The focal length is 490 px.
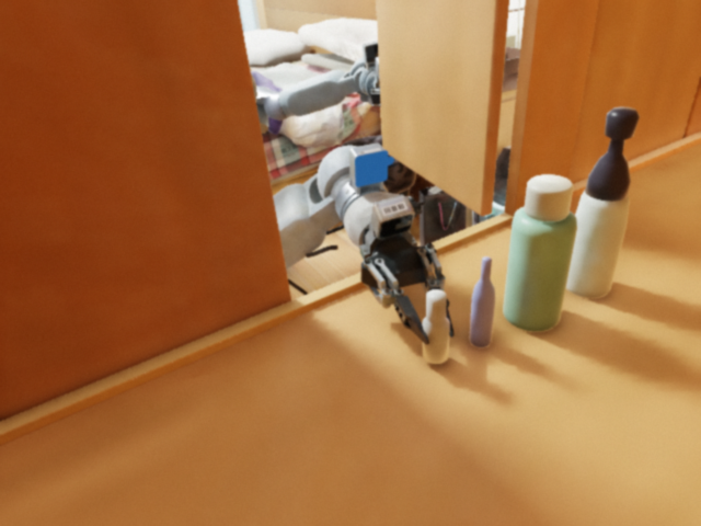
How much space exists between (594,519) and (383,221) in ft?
1.053

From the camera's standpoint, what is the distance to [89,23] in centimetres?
39.2

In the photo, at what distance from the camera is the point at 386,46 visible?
3.035ft

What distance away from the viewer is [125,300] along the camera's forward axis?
508 millimetres

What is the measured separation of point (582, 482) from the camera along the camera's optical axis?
39.9 cm

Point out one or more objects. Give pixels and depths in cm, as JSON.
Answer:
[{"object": "green bottle", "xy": [533, 278], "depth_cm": 51.5}, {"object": "purple bottle", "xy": [479, 296], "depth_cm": 50.4}, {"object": "small white bottle", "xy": [434, 332], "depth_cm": 49.2}]

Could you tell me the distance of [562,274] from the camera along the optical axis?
51.3cm

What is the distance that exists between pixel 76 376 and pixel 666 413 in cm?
57.8

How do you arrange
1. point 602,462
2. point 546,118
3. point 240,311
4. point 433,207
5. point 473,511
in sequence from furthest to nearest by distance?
point 433,207 > point 546,118 > point 240,311 > point 602,462 > point 473,511

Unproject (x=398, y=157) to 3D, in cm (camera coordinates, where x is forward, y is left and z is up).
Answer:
(100.7, -9.7, 21.6)

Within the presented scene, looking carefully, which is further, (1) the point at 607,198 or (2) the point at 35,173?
(1) the point at 607,198

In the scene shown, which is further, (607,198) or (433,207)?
(433,207)

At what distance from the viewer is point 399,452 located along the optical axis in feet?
1.433

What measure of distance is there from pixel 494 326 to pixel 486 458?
7.02 inches

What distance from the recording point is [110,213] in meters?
0.463

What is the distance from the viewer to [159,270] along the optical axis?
1.682 feet

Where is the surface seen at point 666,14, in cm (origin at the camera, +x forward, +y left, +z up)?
(77.6, -49.8, 39.1)

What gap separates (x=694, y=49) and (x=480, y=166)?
18.71 inches
